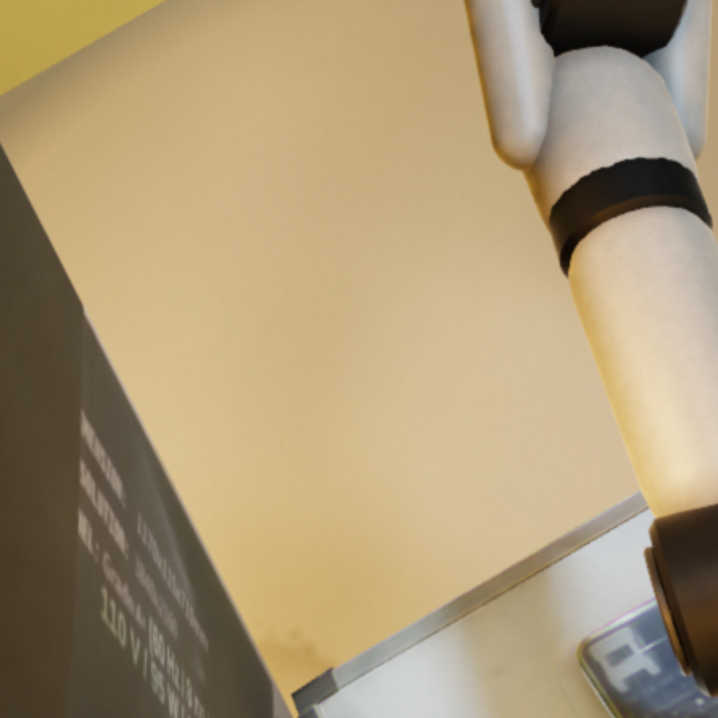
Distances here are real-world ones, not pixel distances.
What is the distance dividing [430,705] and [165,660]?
0.624ft

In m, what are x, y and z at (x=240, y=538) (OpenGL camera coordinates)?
(-0.163, -0.247, -1.775)

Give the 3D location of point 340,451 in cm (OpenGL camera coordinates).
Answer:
(-2.6, -12.9, -180.4)

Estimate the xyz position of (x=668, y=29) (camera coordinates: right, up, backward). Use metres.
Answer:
(0.133, 0.142, -0.552)

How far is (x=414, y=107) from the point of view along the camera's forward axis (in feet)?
7.12

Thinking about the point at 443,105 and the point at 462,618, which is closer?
the point at 462,618

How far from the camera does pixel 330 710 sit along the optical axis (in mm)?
757

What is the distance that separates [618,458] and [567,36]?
45.82 inches

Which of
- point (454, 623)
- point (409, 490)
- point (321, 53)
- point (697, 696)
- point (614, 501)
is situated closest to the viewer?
point (697, 696)

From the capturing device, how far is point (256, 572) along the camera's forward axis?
1.73 meters

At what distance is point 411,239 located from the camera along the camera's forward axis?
1996mm

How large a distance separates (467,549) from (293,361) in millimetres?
439

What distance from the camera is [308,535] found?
5.713 feet

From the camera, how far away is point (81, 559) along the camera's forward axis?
51.2 cm

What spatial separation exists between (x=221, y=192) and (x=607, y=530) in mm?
1545

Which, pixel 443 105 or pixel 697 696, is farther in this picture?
pixel 443 105

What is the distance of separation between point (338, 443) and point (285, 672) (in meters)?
0.34

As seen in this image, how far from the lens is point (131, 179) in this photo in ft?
7.58

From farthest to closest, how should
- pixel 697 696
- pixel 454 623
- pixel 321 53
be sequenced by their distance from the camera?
pixel 321 53 → pixel 454 623 → pixel 697 696

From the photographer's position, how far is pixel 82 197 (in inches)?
91.60

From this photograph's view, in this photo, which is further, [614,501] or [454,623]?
[614,501]

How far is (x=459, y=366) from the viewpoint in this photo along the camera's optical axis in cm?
182.2

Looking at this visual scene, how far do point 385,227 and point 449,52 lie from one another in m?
0.40
